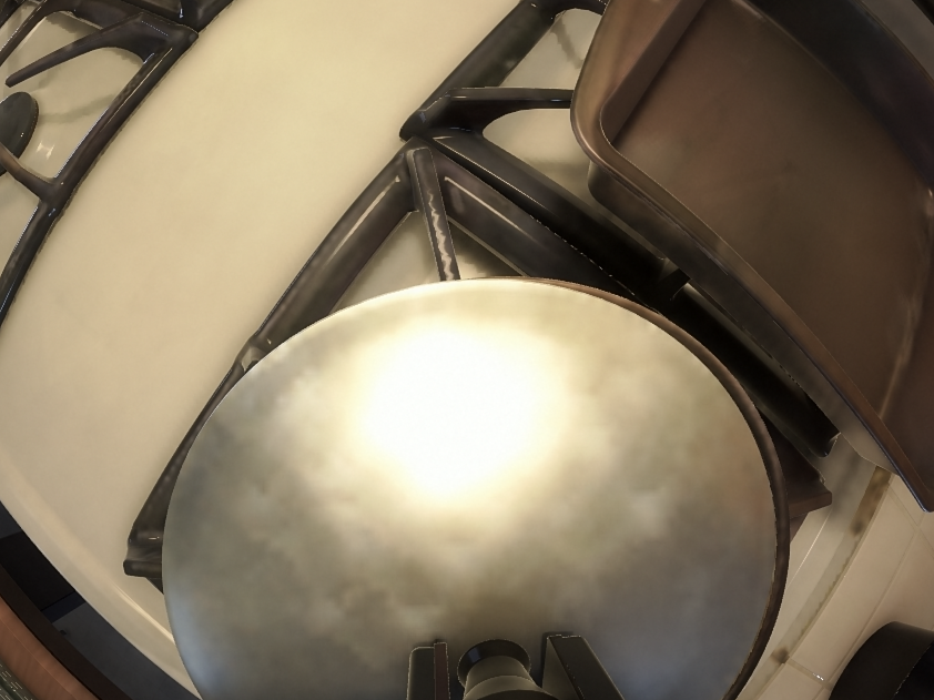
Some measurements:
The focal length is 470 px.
Find how much the baking pan at (749, 195) is above or below the end effector axis, per the wrist camera.
[A] down by 13 cm
[B] up by 13 cm
Answer: [B]
Find how much the grate at (178, 9) is above or below the end effector axis, per the wrist camera.
[A] down by 27 cm
[B] up by 27 cm
Answer: [B]
Tell me the distance between the camera and the grate at (178, 9).
[A] 19 cm
[B] 30 cm
Answer: [A]
What is the depth value of the baking pan at (749, 195)?
[A] 75 cm
[B] 16 cm
[C] 163 cm
[D] 34 cm
Answer: [B]
Horizontally speaking, is the baking pan at (749, 195) right of the tool tip?
[A] Yes
[B] No
Answer: [A]
Is the gripper to the left of the grate at (178, 9) in the image?
[A] Yes
[B] No
Answer: [B]
